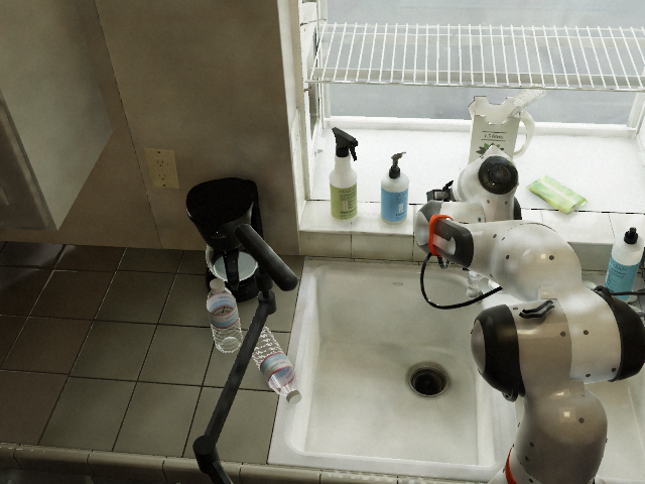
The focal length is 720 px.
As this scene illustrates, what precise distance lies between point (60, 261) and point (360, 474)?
947mm

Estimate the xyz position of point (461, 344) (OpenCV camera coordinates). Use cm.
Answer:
(35.2, 26.0, 181.7)

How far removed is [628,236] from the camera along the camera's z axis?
1.508m

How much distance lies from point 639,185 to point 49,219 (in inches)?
54.47

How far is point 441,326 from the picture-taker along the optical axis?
5.971 feet

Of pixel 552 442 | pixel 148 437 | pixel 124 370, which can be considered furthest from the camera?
pixel 124 370

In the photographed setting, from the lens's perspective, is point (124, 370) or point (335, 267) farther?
point (335, 267)

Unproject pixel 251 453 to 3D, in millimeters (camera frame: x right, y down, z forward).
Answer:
(-139, 413, 1399)

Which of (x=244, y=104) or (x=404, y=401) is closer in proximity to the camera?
(x=244, y=104)

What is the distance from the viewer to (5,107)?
116.8 centimetres

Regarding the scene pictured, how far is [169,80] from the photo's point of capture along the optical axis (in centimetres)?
147.5

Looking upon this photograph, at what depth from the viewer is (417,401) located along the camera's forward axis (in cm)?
176.8

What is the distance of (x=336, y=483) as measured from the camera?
134.2 centimetres

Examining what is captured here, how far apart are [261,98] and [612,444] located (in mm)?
1083

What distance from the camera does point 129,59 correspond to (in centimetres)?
145.3

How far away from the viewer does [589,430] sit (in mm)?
860

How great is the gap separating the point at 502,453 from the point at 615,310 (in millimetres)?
576

